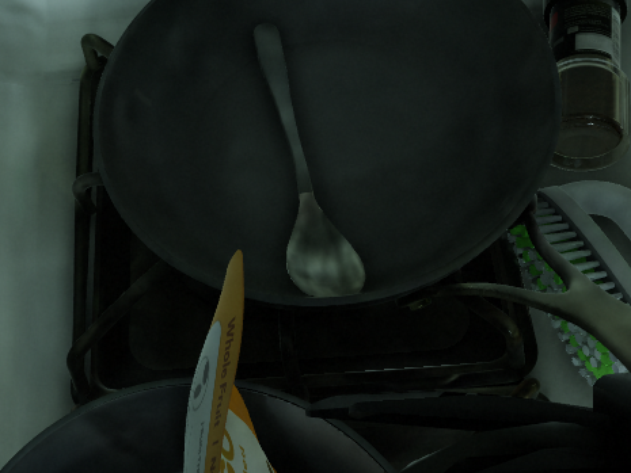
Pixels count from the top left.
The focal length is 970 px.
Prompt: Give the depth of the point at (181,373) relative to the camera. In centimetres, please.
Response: 48.7cm or so.

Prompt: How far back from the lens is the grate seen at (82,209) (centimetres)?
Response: Close to 50.6cm.

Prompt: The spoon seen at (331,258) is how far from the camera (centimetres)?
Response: The spoon seen at (331,258) sits about 44.3cm away.

